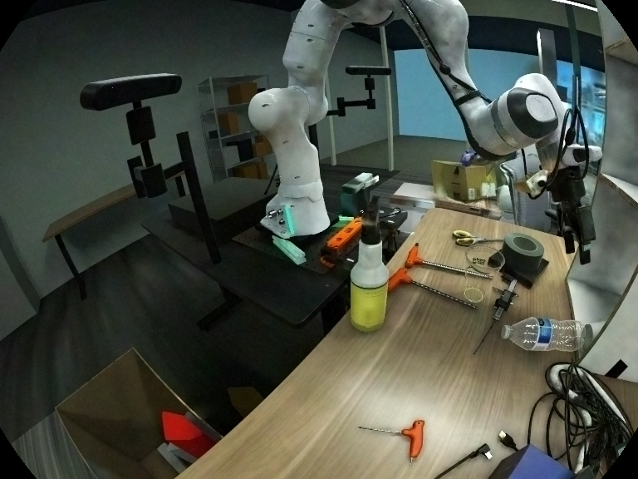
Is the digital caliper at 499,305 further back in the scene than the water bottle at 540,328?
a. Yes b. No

a

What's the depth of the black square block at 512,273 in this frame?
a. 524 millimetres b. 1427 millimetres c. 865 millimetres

a

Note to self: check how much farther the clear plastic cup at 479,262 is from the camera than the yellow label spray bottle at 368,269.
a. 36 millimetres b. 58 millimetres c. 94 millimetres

c

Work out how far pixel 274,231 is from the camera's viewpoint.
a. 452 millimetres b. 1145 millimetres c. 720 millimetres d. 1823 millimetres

c

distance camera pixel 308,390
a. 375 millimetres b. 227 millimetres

a

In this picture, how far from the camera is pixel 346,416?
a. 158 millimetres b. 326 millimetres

b

